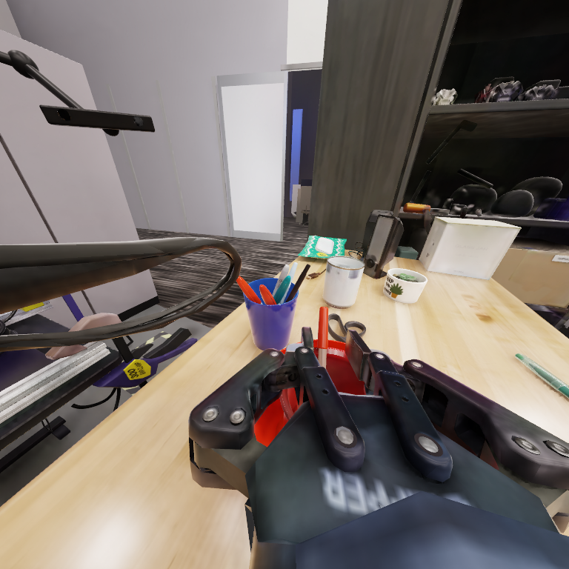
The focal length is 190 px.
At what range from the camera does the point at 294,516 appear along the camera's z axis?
1.75 inches

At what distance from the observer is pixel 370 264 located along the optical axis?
1.752 ft

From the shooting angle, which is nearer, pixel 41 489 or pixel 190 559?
pixel 190 559

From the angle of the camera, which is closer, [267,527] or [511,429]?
[267,527]

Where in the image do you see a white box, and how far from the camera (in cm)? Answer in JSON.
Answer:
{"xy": [484, 253], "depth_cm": 52.7}

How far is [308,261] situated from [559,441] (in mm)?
603

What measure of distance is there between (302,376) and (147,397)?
0.783ft

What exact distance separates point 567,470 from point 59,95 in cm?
84.5

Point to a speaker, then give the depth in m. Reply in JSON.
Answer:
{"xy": [384, 233], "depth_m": 0.496}

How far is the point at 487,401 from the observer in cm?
8.1

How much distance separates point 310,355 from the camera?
11.1 cm

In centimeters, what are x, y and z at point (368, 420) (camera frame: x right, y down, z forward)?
(3.3, 5.3, 7.2)

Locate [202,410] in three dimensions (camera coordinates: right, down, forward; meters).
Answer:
(-0.031, 0.047, 0.070)

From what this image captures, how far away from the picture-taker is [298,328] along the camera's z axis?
0.342 metres

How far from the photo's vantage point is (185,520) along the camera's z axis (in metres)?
0.144

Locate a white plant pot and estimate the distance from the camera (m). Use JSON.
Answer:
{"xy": [396, 287], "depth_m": 0.418}

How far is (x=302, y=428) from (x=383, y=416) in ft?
0.111

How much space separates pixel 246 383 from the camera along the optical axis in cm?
8.4

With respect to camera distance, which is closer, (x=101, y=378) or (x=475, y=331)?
(x=101, y=378)

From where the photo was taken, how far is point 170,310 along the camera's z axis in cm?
12.9
